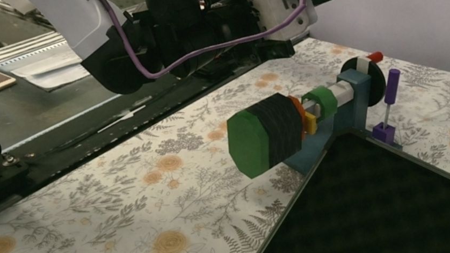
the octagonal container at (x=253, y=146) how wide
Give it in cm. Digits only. 11.5
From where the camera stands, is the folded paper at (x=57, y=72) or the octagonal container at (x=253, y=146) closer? octagonal container
